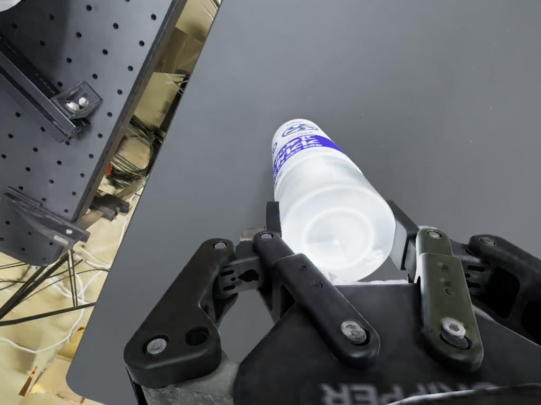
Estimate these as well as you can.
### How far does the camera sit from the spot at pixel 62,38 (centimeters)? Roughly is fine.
32 centimeters

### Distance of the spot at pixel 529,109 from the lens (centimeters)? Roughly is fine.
37 centimeters

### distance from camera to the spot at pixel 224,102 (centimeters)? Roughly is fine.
37 centimeters

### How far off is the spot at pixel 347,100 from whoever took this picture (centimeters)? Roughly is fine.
37 centimeters

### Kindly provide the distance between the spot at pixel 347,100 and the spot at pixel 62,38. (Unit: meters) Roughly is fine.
0.33 meters

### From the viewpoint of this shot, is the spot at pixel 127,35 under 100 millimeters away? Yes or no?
no

